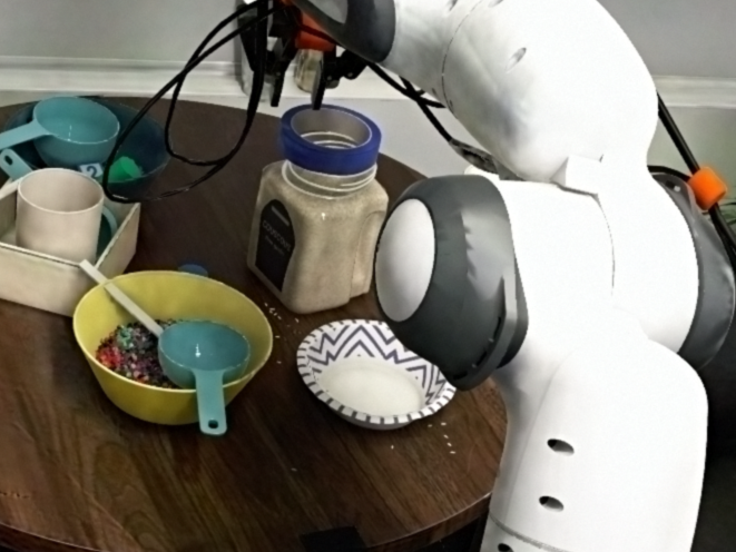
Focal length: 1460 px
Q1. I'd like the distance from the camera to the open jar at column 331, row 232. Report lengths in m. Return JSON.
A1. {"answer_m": 1.39}

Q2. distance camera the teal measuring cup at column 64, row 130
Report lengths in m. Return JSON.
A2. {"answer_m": 1.58}

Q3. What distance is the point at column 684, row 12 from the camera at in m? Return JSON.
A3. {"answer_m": 2.45}

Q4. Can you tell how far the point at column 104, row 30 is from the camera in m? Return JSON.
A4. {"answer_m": 2.17}

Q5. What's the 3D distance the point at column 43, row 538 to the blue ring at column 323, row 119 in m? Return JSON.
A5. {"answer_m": 0.52}

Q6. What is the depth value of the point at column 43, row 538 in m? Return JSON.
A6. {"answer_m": 1.14}

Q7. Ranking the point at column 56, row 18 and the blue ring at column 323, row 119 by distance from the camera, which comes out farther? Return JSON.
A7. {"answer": "point at column 56, row 18"}

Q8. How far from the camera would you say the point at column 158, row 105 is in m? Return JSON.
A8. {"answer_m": 1.74}

